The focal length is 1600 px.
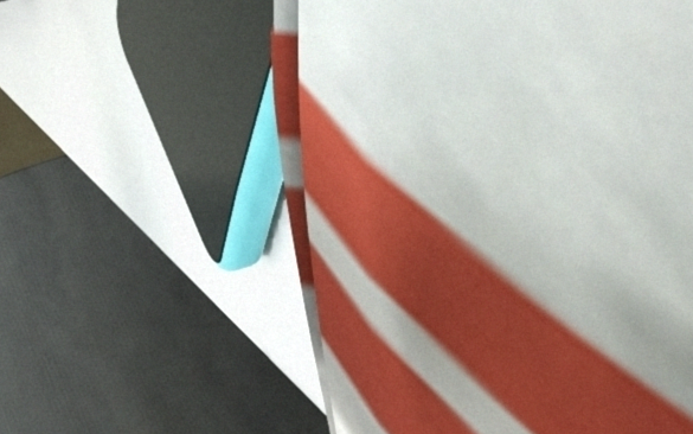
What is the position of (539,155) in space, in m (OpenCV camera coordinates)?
(0.010, -0.003, 0.081)

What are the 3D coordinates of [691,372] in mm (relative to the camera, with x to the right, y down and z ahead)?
(16, 7, 76)

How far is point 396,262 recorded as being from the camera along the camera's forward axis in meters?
0.10

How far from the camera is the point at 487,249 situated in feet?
0.28

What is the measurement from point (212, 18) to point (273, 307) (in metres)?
0.08

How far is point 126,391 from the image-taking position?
0.89m

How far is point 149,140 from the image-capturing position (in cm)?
41.9

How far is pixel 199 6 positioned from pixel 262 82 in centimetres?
3.1

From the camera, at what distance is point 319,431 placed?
2.963ft

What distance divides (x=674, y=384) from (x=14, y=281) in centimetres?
88.4

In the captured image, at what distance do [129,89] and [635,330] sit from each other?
1.165 feet

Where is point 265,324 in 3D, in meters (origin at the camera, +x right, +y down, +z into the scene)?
(-0.018, 0.024, 0.362)

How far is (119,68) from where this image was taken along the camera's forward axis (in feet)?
1.41

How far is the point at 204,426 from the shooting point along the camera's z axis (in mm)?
879

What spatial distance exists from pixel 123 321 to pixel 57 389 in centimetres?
5.8

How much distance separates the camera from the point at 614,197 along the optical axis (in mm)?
77

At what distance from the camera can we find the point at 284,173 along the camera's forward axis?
4.54 inches
